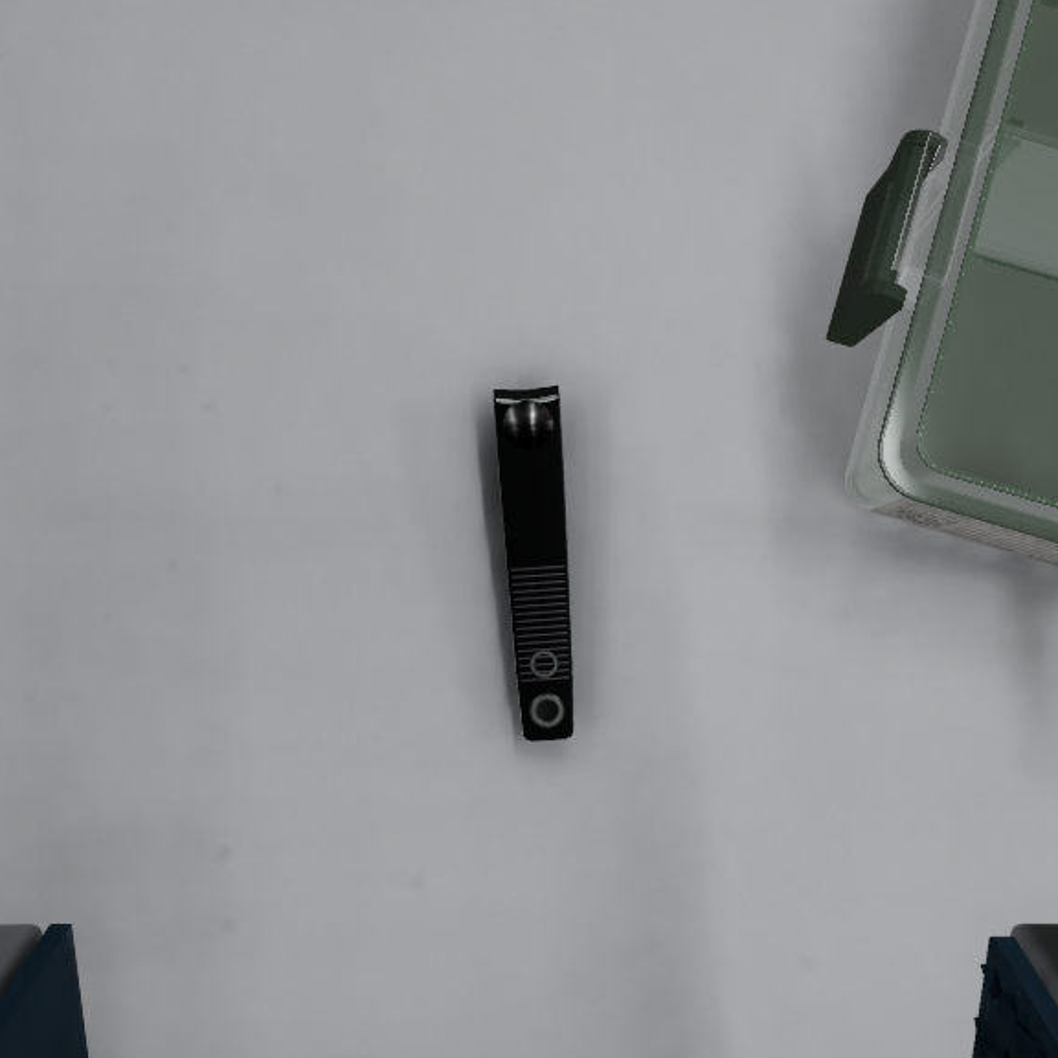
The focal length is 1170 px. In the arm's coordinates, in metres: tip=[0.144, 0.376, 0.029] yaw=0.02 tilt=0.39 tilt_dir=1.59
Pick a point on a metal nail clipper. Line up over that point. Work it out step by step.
Metal nail clipper: pixel (551, 662)
Where the gripper would land: (534, 861)
Offset right in the picture: about 0.004 m
Offset up in the picture: about 0.032 m
Picture right, in the arm's axes = (cos(yaw), sin(yaw)) = (cos(0.02), sin(0.02)) = (1.000, 0.020)
Picture up, in the arm's axes = (-sin(yaw), cos(yaw)) = (-0.020, 1.000)
Move = offset right * picture right + offset up * picture up = 0.004 * (1.000, 0.020) + 0.032 * (-0.020, 1.000) = (0.003, 0.032) m
Target = tip + move = (0.144, 0.376) + (0.003, 0.032) = (0.147, 0.408) m
Distance to move = sqrt(0.003^2 + 0.032^2) = 0.032 m
Lined up before the move (within 0.02 m)? 0.032 >= 0.02, so no
